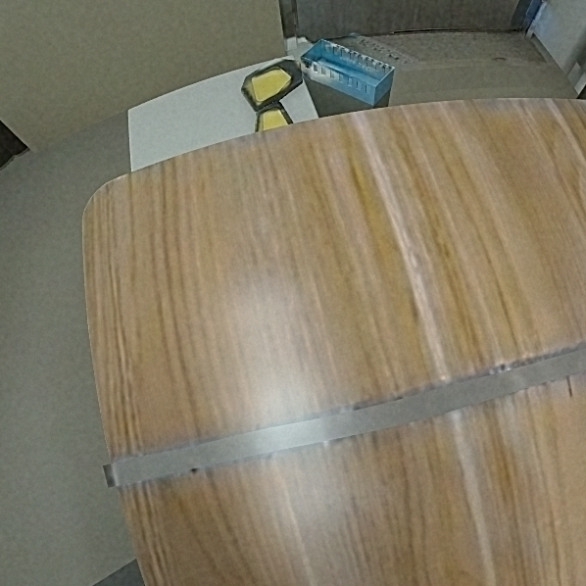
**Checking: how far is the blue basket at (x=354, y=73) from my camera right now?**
roughly 102.2 cm

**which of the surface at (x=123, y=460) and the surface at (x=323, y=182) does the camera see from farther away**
the surface at (x=323, y=182)

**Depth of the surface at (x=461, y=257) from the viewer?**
roughly 25.7 cm

